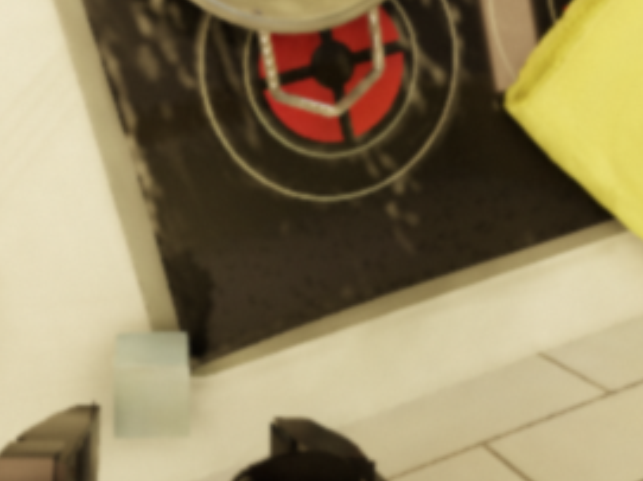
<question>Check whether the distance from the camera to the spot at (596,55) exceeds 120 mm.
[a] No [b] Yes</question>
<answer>[b] Yes</answer>
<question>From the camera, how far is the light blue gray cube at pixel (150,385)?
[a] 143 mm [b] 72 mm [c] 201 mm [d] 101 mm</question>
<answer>[c] 201 mm</answer>
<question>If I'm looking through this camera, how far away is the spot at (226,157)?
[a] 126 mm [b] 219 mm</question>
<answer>[b] 219 mm</answer>
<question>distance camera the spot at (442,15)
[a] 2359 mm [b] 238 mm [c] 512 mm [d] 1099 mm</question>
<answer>[b] 238 mm</answer>
